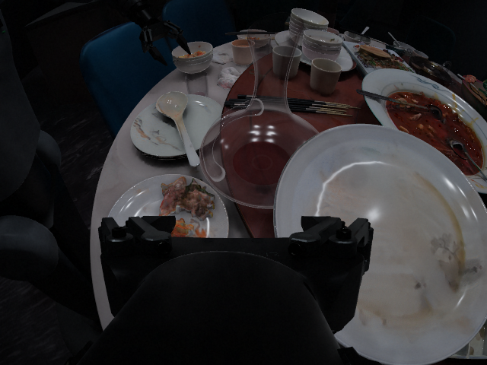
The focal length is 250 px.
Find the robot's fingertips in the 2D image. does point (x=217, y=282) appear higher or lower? Lower.
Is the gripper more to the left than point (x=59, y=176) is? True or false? False.
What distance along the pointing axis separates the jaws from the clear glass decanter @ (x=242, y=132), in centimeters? 13.8 centimeters.
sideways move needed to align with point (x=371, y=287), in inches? Right by 5.2 inches.
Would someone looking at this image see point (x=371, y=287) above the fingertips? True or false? False.
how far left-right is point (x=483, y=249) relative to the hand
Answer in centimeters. Right by 31.1 centimeters.
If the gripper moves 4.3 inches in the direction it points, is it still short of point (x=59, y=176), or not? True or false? True.
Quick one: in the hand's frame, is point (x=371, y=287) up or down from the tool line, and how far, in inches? Down by 3.0 inches.
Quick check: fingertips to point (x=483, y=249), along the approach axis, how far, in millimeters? 11 millimeters.
